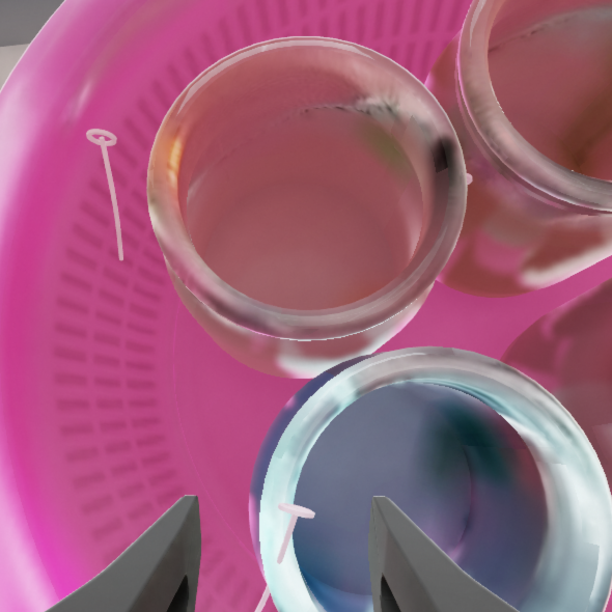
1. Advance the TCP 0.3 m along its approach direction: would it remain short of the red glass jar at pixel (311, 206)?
no
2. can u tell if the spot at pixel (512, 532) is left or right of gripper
Right.
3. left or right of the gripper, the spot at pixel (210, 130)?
The answer is left.
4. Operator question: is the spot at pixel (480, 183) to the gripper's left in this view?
no
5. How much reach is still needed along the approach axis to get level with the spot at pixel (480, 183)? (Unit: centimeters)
Estimated 7.0 cm.
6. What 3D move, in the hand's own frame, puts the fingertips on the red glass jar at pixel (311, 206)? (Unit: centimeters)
Go 1.0 cm to the right, 3.6 cm up and 13.8 cm forward.
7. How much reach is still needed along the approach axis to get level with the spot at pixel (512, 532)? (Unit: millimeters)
Still 41 mm.
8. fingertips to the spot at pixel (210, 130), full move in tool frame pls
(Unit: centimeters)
In the gripper's frame, the offset from the fingertips to the spot at pixel (210, 130) is 2.0 cm to the left, 7.0 cm up and 6.9 cm forward.
